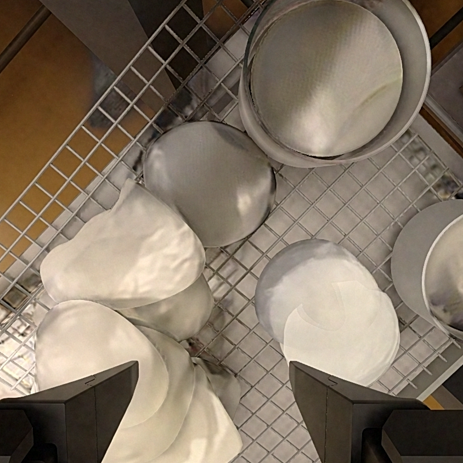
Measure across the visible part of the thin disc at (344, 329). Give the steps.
Real size ≈ 12.8 cm
Edge pixels: (289, 315), (399, 343)
Apparent size = √((399 - 289)² + (343 - 315)²) = 114 px
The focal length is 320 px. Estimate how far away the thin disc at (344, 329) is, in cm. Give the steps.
Distance from the camera = focal length · real size / apparent size = 320 · 12.8 / 114 = 35.9 cm
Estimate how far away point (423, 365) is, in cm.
38.8
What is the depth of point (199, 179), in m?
0.313
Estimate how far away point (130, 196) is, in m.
0.287
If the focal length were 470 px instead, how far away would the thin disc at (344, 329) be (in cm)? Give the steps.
Distance from the camera = focal length · real size / apparent size = 470 · 12.8 / 114 = 52.8 cm
